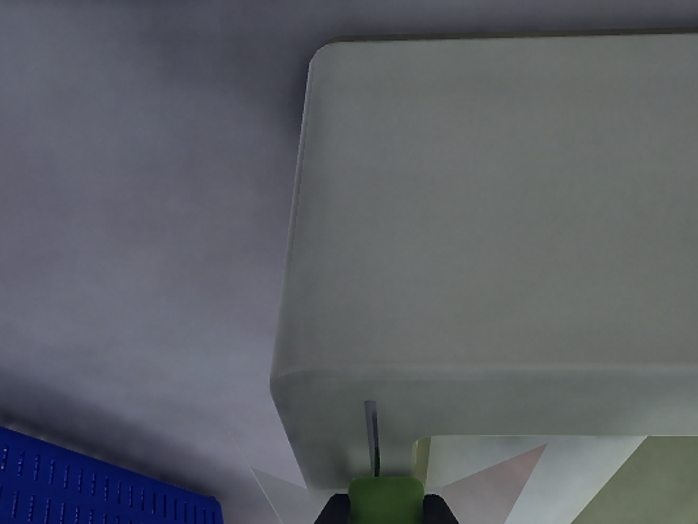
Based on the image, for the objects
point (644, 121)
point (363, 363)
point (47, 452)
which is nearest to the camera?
point (363, 363)

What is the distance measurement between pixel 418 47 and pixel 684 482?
3.97 inches

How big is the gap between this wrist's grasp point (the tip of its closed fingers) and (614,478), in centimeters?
9.2

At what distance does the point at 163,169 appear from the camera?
145mm

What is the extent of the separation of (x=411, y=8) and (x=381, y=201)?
43 millimetres

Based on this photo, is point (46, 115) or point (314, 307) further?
point (46, 115)

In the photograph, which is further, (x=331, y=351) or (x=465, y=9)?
(x=465, y=9)

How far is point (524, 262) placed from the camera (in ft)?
0.260

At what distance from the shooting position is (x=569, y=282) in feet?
0.253

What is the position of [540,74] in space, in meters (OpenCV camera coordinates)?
(0.031, -0.030, 0.101)

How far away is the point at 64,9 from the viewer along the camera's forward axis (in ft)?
0.371

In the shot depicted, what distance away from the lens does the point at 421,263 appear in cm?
8.0

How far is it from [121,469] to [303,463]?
0.780 ft

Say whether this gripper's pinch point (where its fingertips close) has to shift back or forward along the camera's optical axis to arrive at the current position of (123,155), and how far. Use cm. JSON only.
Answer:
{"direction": "forward", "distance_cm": 3.8}

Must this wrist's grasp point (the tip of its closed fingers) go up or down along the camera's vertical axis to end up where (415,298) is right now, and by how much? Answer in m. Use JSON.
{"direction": "up", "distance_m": 0.039}

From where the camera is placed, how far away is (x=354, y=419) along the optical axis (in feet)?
0.269

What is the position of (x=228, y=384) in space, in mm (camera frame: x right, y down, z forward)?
(-45, 46, 238)

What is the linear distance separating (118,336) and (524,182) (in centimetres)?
16.2

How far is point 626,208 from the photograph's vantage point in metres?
0.083

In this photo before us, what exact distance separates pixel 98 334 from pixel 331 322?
15.6 cm

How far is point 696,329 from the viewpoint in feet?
0.237

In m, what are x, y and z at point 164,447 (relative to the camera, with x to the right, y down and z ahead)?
(-0.085, 0.086, 0.295)

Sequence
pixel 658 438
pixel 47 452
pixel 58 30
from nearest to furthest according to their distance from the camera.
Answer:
pixel 58 30, pixel 658 438, pixel 47 452

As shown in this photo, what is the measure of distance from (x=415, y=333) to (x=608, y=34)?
0.231 ft

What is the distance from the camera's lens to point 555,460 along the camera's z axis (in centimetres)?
11.0

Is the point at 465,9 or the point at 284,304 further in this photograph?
the point at 465,9

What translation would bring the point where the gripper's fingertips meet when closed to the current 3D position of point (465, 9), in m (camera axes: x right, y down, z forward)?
(0.014, -0.087, 0.006)
